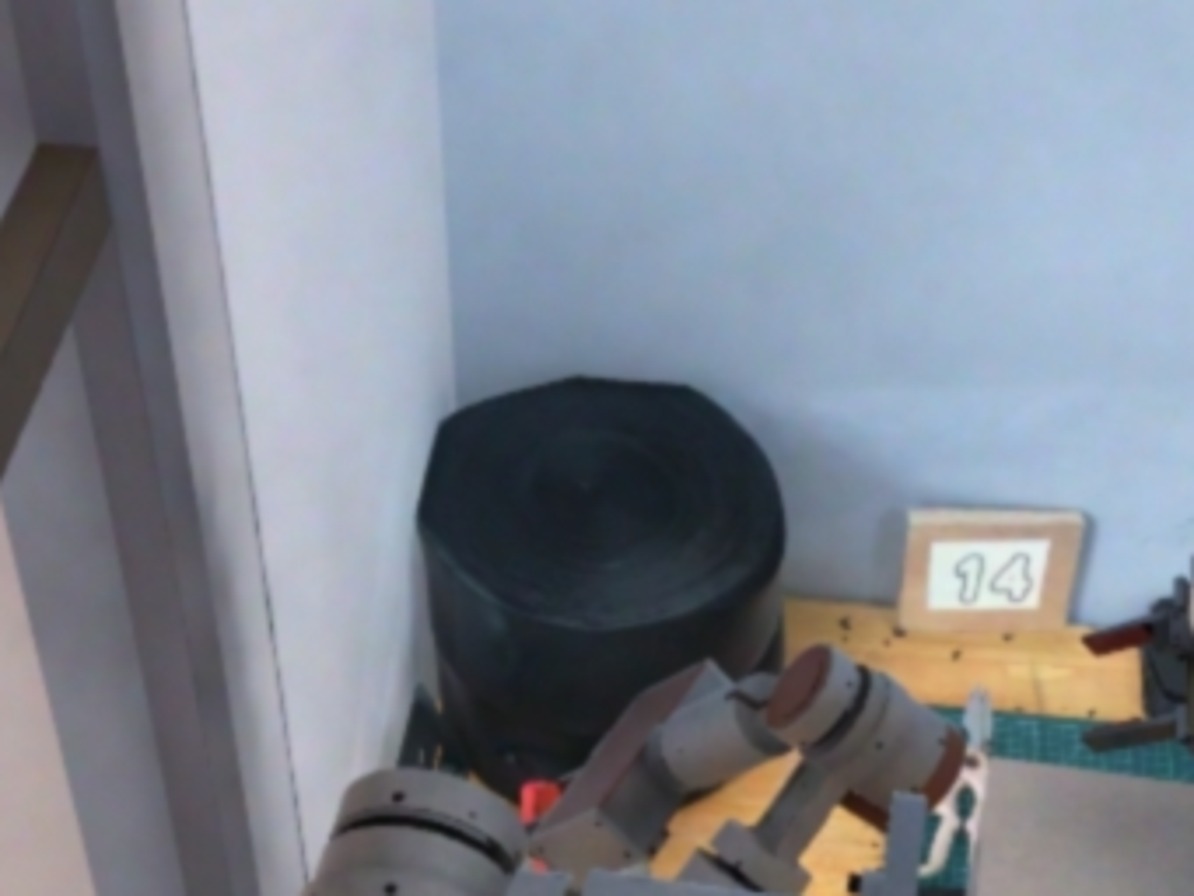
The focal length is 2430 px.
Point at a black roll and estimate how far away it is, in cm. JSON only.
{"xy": [663, 498], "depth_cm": 178.7}
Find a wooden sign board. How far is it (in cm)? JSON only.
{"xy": [968, 547], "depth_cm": 191.6}
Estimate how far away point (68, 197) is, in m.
1.044
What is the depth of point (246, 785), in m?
1.456
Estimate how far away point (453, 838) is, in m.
1.126
